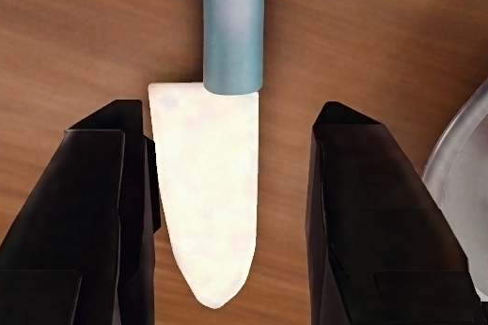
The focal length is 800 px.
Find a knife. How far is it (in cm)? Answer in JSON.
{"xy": [201, 189], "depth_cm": 20.6}
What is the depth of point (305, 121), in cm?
20.0
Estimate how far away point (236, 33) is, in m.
0.172
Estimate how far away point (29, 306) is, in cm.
8.5
